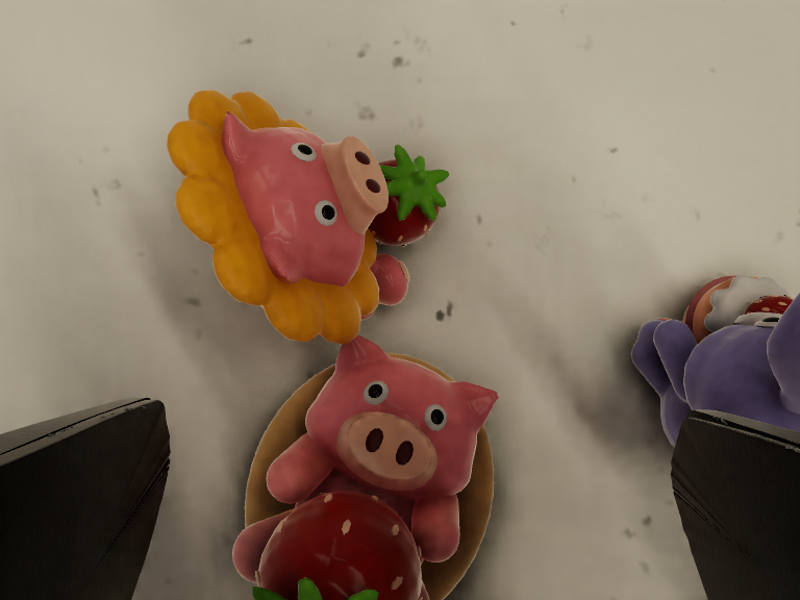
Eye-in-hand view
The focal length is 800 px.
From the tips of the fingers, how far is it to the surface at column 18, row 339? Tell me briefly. 12.1 centimeters from the fingertips.
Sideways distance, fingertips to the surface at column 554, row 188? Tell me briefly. About 3.9 centimeters right, I think.
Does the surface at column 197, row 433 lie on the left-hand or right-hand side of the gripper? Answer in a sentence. Pretty sure it's left.
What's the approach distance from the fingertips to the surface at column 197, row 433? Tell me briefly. Roughly 4.1 centimeters ahead of the tips.
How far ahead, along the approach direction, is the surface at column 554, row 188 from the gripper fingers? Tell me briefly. 9.5 centimeters ahead.
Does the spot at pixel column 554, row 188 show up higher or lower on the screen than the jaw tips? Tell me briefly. The spot at pixel column 554, row 188 is higher in the photo.
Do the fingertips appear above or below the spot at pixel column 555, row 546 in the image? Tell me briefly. The fingertips appear above the spot at pixel column 555, row 546 in the image.
